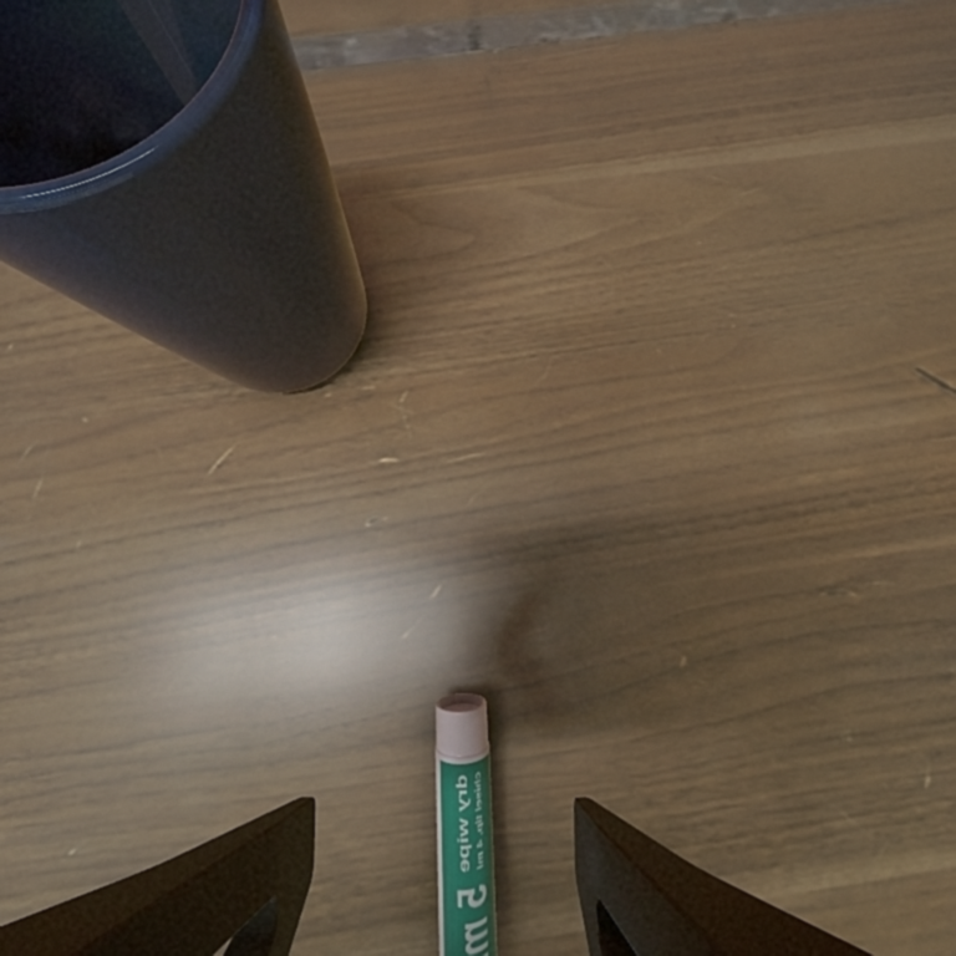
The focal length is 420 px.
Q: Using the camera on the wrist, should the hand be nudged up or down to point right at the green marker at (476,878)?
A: down
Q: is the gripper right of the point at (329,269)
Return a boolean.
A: True
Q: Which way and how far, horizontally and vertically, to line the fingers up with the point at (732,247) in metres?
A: 0.115 right / 0.171 up
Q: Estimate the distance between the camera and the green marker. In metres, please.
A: 0.128
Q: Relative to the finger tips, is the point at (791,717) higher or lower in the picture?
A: Higher
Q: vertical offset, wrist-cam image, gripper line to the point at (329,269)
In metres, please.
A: 0.128 up
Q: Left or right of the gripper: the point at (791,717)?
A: right
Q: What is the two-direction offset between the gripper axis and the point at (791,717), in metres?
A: 0.119 right / 0.015 down
